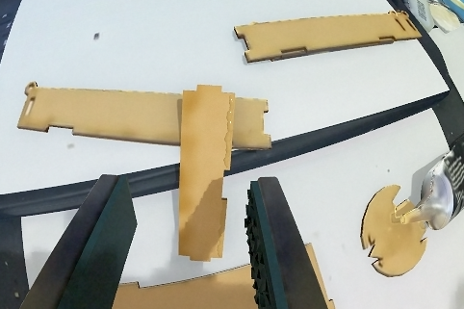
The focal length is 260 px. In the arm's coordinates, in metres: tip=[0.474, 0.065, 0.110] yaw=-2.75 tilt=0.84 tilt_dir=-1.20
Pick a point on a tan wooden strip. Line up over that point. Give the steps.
Tan wooden strip: pixel (198, 122)
Spot straight below the gripper: (194, 216)
Gap right in the image ≈ 0.002 m
Gap up in the image ≈ 0.035 m
Image right, in the arm's axes = (cos(yaw), sin(yaw)) = (cos(-2.75), sin(-2.75)) = (-0.924, -0.382)
Image up, in the arm's axes = (-sin(yaw), cos(yaw)) = (0.382, -0.924)
Move = gap right × image right + gap up × image up = 0.002 × (-0.924, -0.382) + 0.035 × (0.382, -0.924) = (0.012, -0.033) m
Goal = tip + move = (0.474, 0.065) + (0.012, -0.033) = (0.486, 0.032) m
Distance to move = √(0.012² + (-0.033)²) = 0.035 m
Lined up before moving (within 0.02 m)? 0.035 ≥ 0.02, so no
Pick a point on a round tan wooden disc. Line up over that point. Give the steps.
Round tan wooden disc: pixel (379, 217)
Spot straight below the gripper: (194, 216)
Gap right in the image ≈ 0.103 m
Gap up in the image ≈ -0.007 m
Image right, in the arm's axes = (cos(yaw), sin(yaw)) = (cos(-2.75), sin(-2.75)) = (-0.924, -0.382)
Image up, in the arm's axes = (-sin(yaw), cos(yaw)) = (0.382, -0.924)
Move = gap right × image right + gap up × image up = 0.103 × (-0.924, -0.382) + (-0.007) × (0.382, -0.924) = (-0.098, -0.033) m
Goal = tip + move = (0.474, 0.065) + (-0.098, -0.033) = (0.376, 0.032) m
Distance to move = √((-0.098)² + (-0.033)²) = 0.103 m
Lined up before moving (within 0.02 m)? 0.103 ≥ 0.02, so no
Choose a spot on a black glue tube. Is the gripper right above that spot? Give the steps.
Black glue tube: pixel (453, 187)
Spot straight below the gripper: (194, 216)
Gap right in the image ≈ 0.159 m
Gap up in the image ≈ 0.000 m
Image right, in the arm's axes = (cos(yaw), sin(yaw)) = (cos(-2.75), sin(-2.75)) = (-0.924, -0.382)
Image up, in the arm's axes = (-sin(yaw), cos(yaw)) = (0.382, -0.924)
Move = gap right × image right + gap up × image up = 0.159 × (-0.924, -0.382) + 0.000 × (0.382, -0.924) = (-0.147, -0.061) m
Goal = tip + move = (0.474, 0.065) + (-0.147, -0.061) = (0.327, 0.004) m
Distance to move = √((-0.147)² + (-0.061)²) = 0.159 m
Lined up (within 0.02 m)? 0.159 ≥ 0.02, so no
